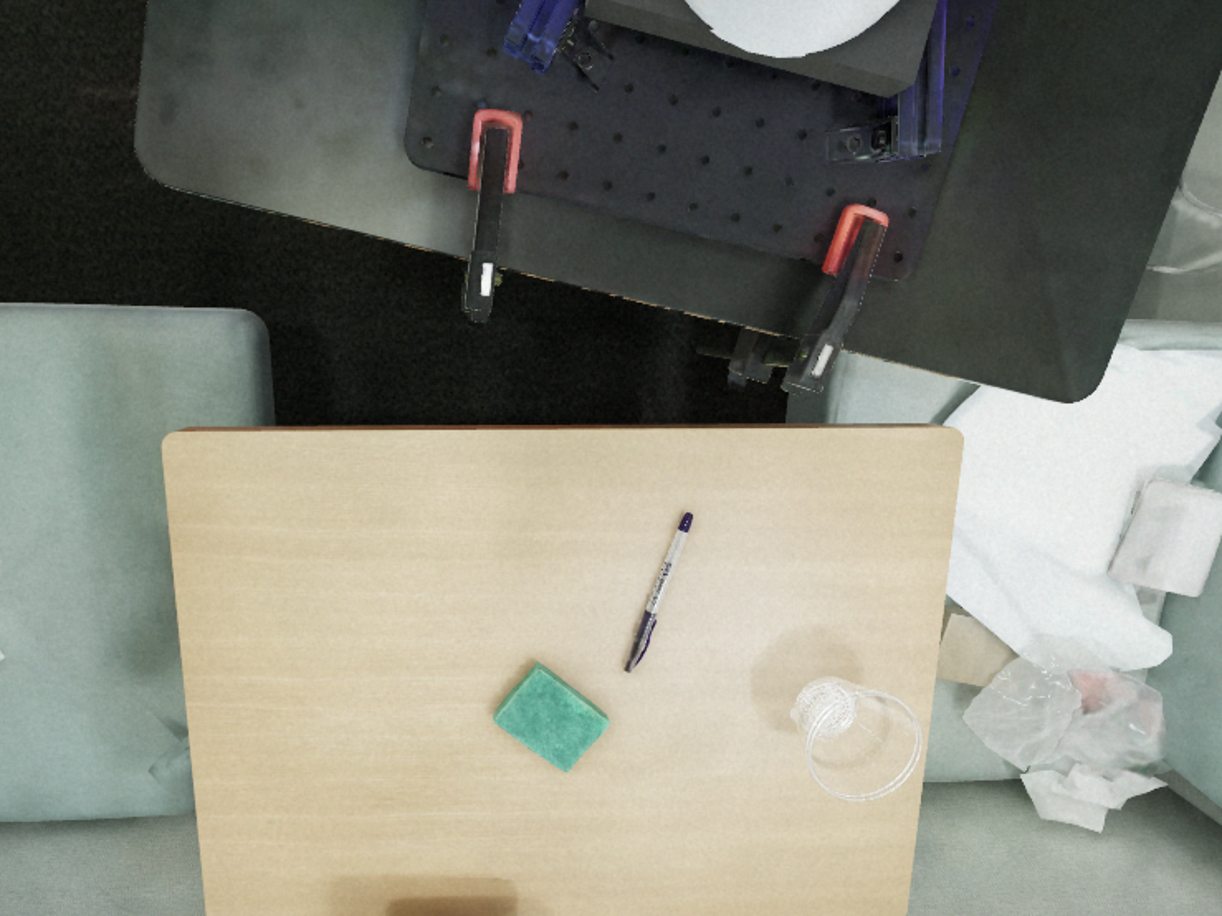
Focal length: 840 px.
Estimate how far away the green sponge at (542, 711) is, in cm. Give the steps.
Actual size ≈ 8.3 cm
Opposite edges: (512, 688), (588, 747)
Size in the image = sqrt((588 - 512)^2 + (747 - 688)^2) = 96 px
Depth = focal length * actual size / size in the image = 840 * 8.3 / 96 = 72.6 cm
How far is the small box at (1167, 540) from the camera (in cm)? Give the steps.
Actual size ≈ 13.0 cm
Opposite edges: (1154, 588), (1185, 482)
Size in the image = sqrt((1185 - 1154)^2 + (588 - 482)^2) = 110 px
Depth = focal length * actual size / size in the image = 840 * 13.0 / 110 = 99.3 cm
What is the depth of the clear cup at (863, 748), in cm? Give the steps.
Actual size ≈ 9.5 cm
Opposite edges: (822, 790), (907, 705)
Size in the image = sqrt((907 - 822)^2 + (790 - 705)^2) = 120 px
Depth = focal length * actual size / size in the image = 840 * 9.5 / 120 = 66.5 cm
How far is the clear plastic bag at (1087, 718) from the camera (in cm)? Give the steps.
Actual size ≈ 18.0 cm
Opposite edges: (1023, 770), (1137, 679)
Size in the image = sqrt((1137 - 1023)^2 + (770 - 679)^2) = 146 px
Depth = focal length * actual size / size in the image = 840 * 18.0 / 146 = 103.6 cm
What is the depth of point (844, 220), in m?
0.477
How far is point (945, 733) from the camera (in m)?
1.109
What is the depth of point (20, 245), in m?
1.264
